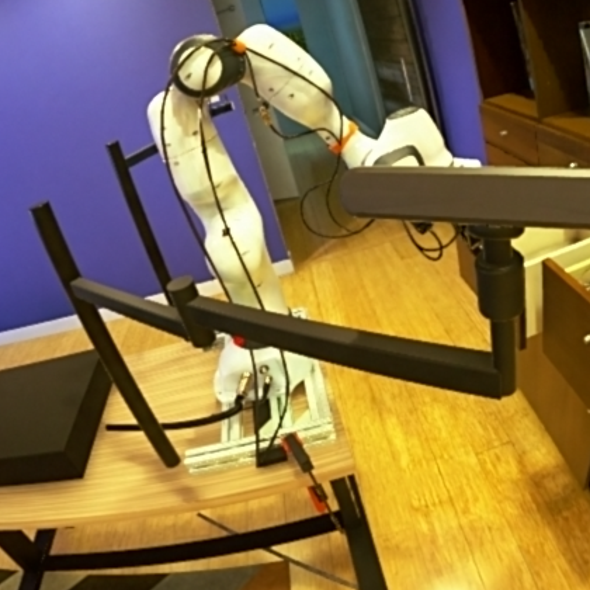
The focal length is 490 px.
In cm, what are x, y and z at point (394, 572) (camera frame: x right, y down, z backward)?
(29.3, 85.0, -131.2)

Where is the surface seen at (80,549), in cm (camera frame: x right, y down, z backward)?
(-79.3, 101.7, -160.5)

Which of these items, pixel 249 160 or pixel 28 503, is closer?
pixel 28 503

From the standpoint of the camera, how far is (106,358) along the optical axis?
0.75 m

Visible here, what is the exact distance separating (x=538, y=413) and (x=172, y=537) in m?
1.36

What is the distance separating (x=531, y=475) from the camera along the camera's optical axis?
1435 mm

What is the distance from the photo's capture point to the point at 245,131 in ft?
8.70

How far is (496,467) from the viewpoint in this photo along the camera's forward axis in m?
1.52

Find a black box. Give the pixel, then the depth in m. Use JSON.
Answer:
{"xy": [4, 448], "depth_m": 0.947}

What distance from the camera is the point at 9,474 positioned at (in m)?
0.94

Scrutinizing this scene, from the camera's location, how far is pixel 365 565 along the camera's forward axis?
1227 mm

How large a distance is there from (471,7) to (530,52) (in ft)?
1.18

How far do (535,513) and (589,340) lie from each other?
92.4 centimetres

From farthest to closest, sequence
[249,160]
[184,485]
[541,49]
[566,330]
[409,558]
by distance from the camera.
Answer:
[249,160] → [409,558] → [541,49] → [184,485] → [566,330]

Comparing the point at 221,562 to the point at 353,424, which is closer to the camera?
the point at 221,562

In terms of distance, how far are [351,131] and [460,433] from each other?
1242 millimetres

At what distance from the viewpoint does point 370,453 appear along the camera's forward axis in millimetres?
1753

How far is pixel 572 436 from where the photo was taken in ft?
4.32
